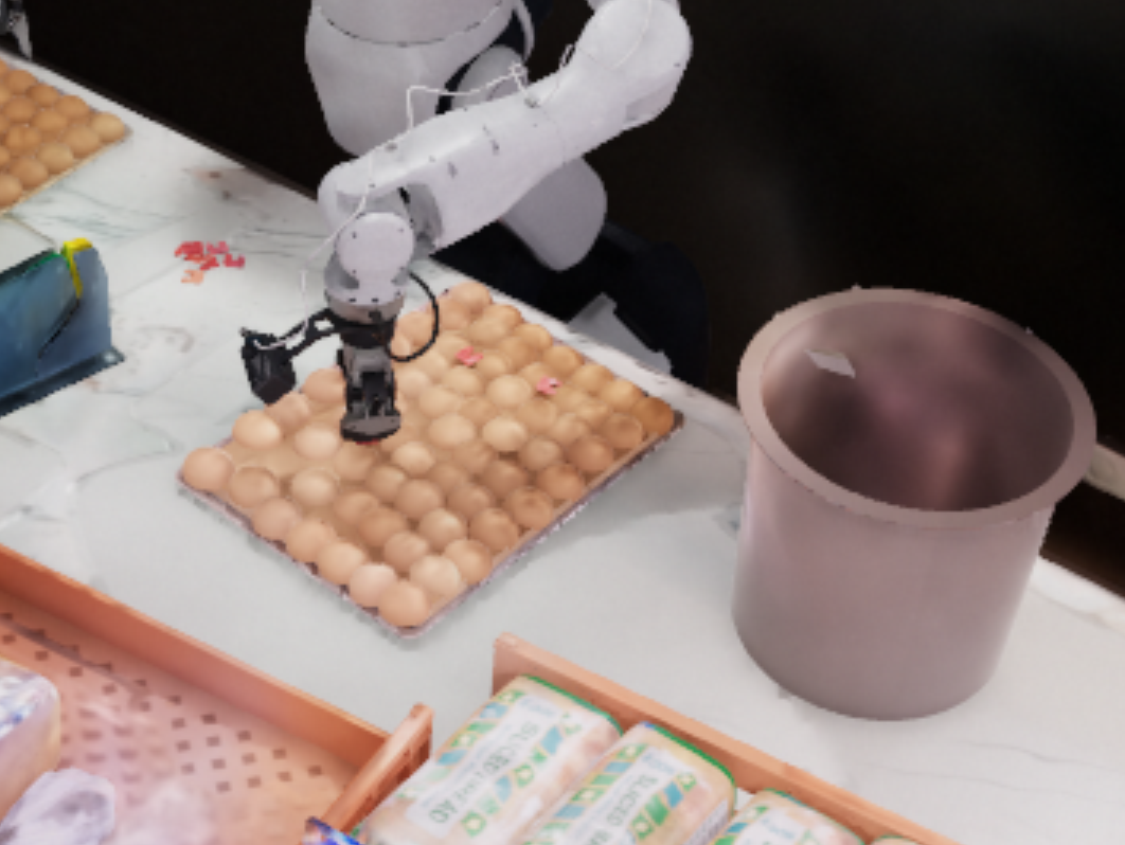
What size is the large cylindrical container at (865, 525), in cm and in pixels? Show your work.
Actual size ≈ 40.7 cm
Edge pixels: (907, 720), (920, 292)
Size in pixels = sqrt((920 - 907)^2 + (720 - 292)^2) = 428 px
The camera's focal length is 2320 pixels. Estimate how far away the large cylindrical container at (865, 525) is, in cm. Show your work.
Depth = focal length * actual size / size in pixels = 2320 * 40.7 / 428 = 220.6 cm
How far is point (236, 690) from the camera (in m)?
2.095
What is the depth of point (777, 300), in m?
3.444
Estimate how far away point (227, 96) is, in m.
3.868
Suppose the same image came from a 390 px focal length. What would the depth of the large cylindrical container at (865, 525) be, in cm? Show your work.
Depth = focal length * actual size / size in pixels = 390 * 40.7 / 428 = 37.1 cm
